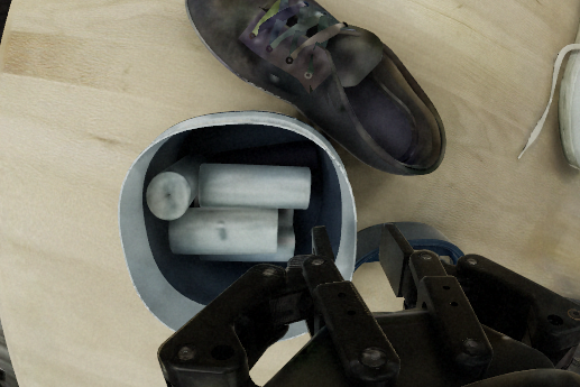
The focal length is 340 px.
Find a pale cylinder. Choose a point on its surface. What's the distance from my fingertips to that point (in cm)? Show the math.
Where the fingertips would meet: pixel (352, 242), depth ~ 17.4 cm
Pale cylinder: pixel (201, 238), depth ~ 23.3 cm
Ahead = object depth - fingertip depth = 23.3 - 17.4 = 5.9 cm
Right of the fingertips ~ -9.8 cm
Down from the fingertips ~ 0.2 cm
Straight-line distance = sqrt(ahead**2 + right**2 + down**2) = sqrt(5.9**2 + (-9.8)**2 + 0.2**2) = 11.4 cm
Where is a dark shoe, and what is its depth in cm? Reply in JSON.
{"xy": [250, 38], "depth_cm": 20.2}
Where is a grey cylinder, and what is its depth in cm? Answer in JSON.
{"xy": [184, 183], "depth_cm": 19.7}
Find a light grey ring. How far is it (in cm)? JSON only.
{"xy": [134, 249], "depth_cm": 18.0}
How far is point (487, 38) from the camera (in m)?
0.258
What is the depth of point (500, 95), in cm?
27.9
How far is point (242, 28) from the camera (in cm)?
20.4
